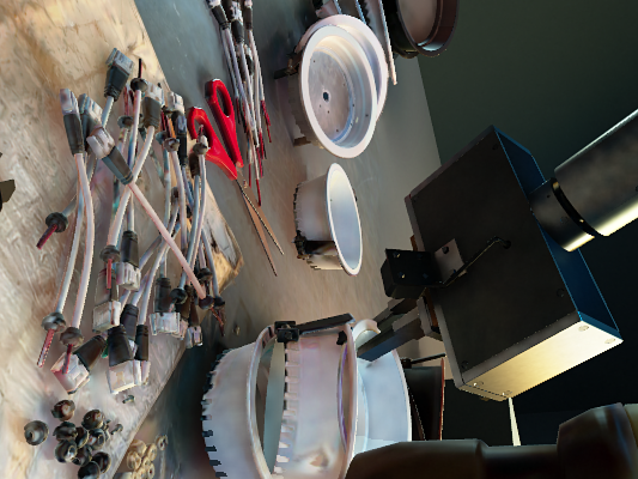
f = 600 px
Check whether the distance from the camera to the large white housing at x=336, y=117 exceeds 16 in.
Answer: Yes.
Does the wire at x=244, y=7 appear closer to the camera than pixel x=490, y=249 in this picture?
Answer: No.
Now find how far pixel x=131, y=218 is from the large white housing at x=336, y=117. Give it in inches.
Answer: 16.0 in.
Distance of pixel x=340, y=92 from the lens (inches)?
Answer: 27.7 in.
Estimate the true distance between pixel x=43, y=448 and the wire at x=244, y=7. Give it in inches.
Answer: 17.0 in.
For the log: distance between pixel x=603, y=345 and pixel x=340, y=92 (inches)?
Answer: 18.4 in.
